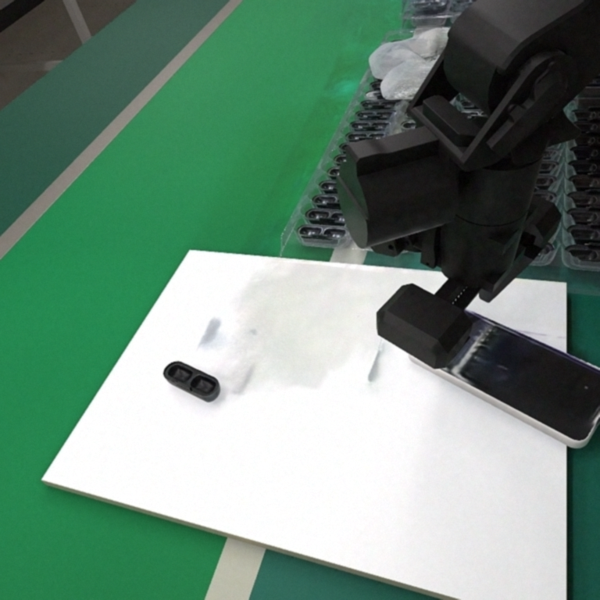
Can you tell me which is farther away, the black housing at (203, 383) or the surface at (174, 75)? surface at (174, 75)
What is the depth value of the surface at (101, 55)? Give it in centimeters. 128.9
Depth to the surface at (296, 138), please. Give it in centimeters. 87.0
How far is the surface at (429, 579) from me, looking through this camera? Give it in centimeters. 39.5
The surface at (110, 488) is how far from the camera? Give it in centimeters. 49.1
